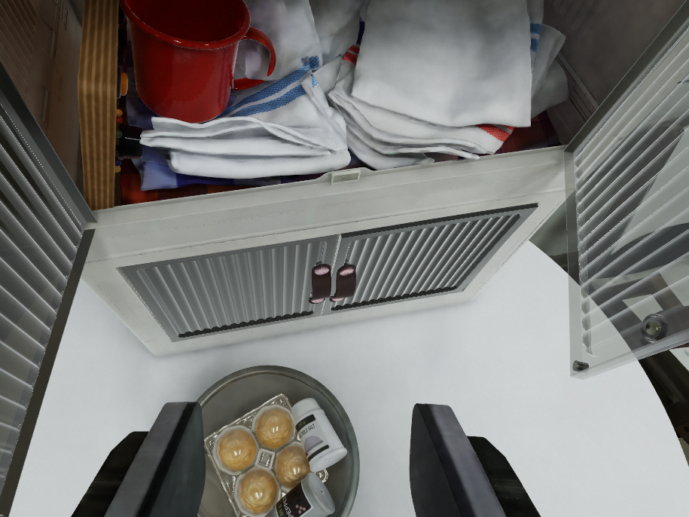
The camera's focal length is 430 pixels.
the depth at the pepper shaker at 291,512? 0.423 m
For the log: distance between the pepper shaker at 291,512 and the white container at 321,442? 0.073 m
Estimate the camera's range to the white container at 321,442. 0.449 m
